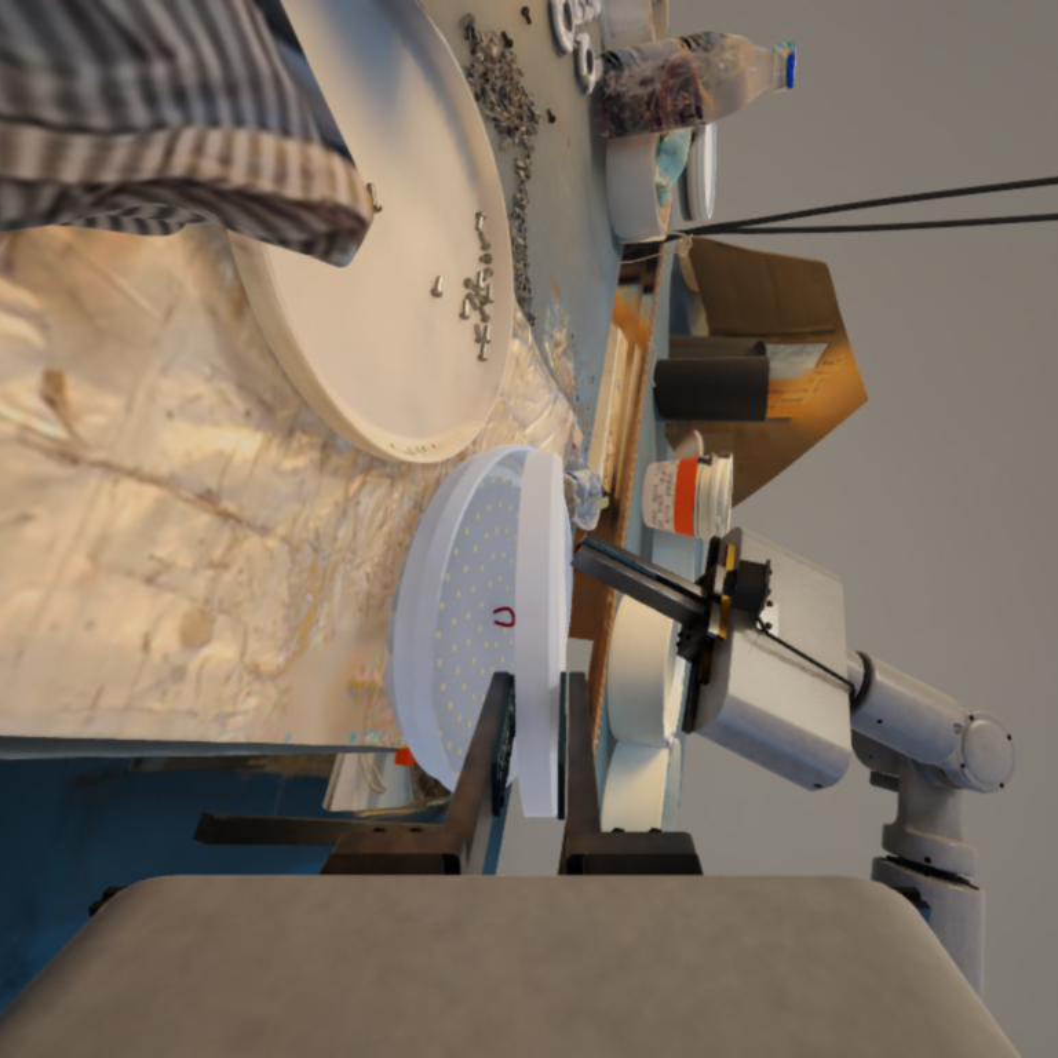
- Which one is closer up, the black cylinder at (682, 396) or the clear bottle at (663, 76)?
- The clear bottle.
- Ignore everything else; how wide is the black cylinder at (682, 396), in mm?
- ~86 millimeters.
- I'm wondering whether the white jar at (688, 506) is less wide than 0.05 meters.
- No.
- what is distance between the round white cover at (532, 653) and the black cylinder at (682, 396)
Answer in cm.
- ~64.8 centimeters.
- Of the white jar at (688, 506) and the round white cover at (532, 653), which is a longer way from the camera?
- The white jar.
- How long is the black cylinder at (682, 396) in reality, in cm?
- ~15.0 centimeters.
